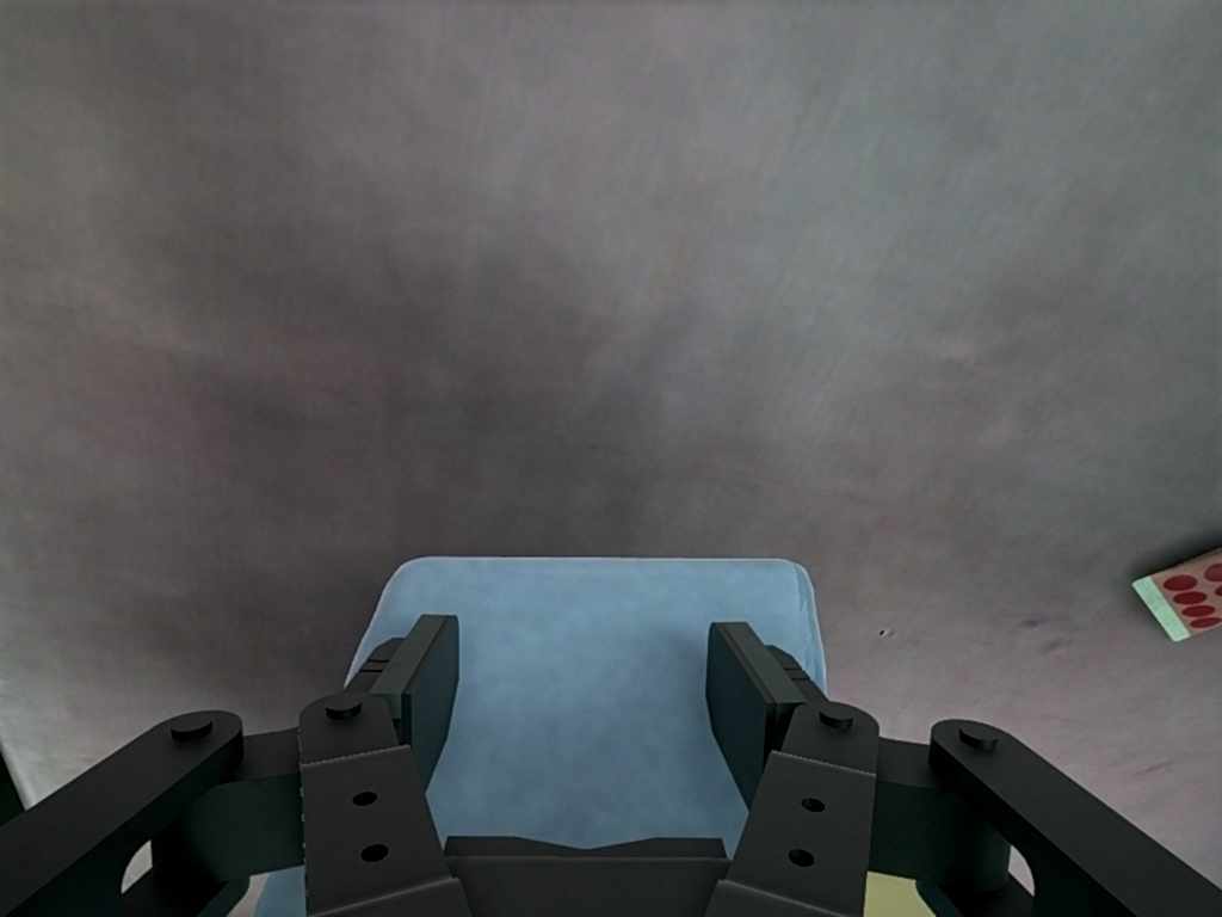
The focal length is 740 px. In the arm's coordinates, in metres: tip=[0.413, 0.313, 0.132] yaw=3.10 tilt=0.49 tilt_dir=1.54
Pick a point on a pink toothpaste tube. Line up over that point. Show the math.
Pink toothpaste tube: pixel (1171, 590)
Spot straight below the gripper: (589, 404)
Offset right in the picture: about 0.216 m
Offset up in the picture: about -0.070 m
Picture right, in the arm's axes = (cos(yaw), sin(yaw)) = (cos(3.10), sin(3.10)) = (-0.999, 0.042)
Picture up, in the arm's axes = (-sin(yaw), cos(yaw)) = (-0.042, -0.999)
Move = offset right * picture right + offset up * picture up = 0.216 * (-0.999, 0.042) + (-0.070) * (-0.042, -0.999) = (-0.213, 0.079) m
Target = tip + move = (0.413, 0.313) + (-0.213, 0.079) = (0.200, 0.392) m
Distance to move = sqrt((-0.213)^2 + 0.079^2) = 0.227 m
Already lined up (within 0.02 m)? 0.227 >= 0.02, so no
